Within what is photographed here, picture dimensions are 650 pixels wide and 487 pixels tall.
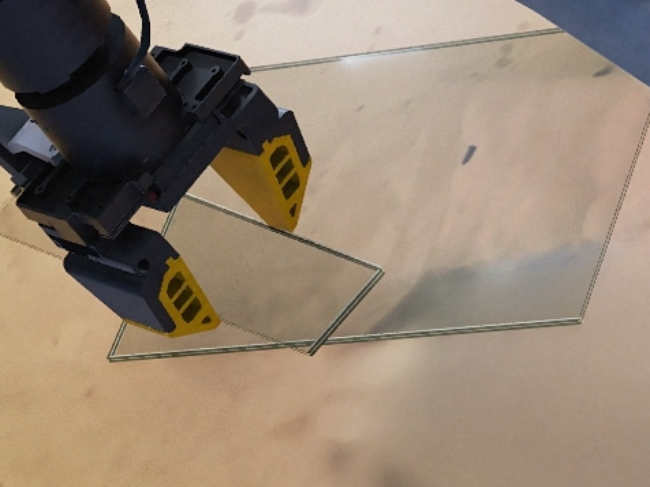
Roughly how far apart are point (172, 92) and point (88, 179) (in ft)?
0.172

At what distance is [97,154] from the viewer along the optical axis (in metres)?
1.665

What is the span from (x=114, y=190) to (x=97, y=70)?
5.6 cm

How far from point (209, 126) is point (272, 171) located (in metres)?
0.049

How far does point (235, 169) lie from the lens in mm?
1735

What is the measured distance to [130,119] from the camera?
1.658 metres

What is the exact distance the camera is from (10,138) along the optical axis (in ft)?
5.730

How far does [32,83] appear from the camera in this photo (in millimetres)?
1641

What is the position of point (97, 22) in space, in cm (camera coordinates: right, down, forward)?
(-9.5, -9.3, 164.2)

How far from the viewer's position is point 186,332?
1715mm

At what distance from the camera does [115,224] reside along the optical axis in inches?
65.57

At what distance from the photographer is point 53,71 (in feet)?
5.369

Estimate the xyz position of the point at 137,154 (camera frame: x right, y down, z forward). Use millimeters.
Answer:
(-80, -38, 1667)

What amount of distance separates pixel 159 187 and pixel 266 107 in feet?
0.207

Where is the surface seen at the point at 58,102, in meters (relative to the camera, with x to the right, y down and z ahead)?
(-0.113, -0.059, 1.649)

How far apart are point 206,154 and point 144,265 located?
0.179 ft

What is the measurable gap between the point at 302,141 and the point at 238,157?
0.029m

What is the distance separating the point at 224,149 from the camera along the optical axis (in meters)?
1.724
